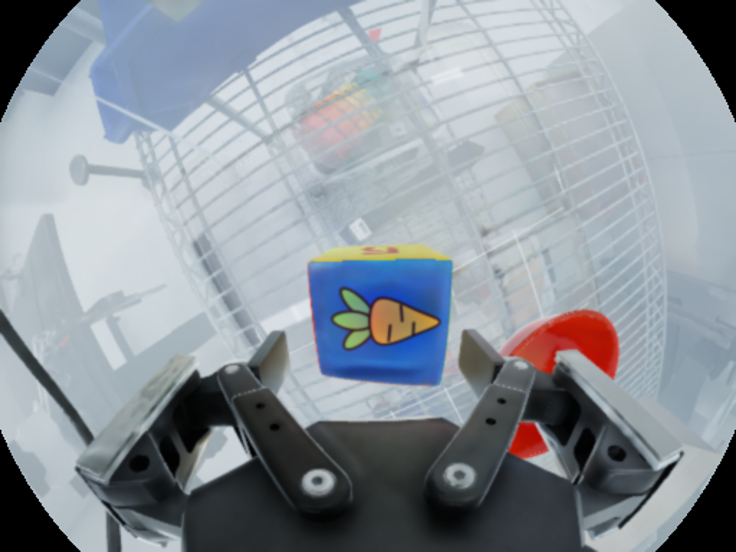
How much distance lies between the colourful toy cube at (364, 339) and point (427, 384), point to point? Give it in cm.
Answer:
It comes to 4.9 cm.
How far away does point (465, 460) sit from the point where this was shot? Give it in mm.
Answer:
It's roughly 42 mm from the lens.
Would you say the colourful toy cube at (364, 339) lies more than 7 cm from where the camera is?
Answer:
Yes
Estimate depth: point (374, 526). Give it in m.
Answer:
That's 0.033 m.
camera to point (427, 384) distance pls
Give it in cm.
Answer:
Depth: 15.4 cm.
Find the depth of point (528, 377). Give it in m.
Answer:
Around 0.074 m.
